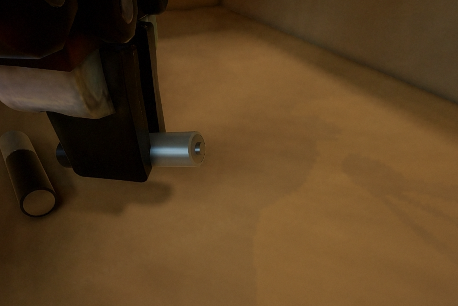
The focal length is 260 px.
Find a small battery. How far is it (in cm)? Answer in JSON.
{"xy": [176, 153], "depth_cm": 7.1}
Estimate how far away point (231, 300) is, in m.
0.07
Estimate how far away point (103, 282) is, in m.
0.07
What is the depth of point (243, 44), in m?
0.23
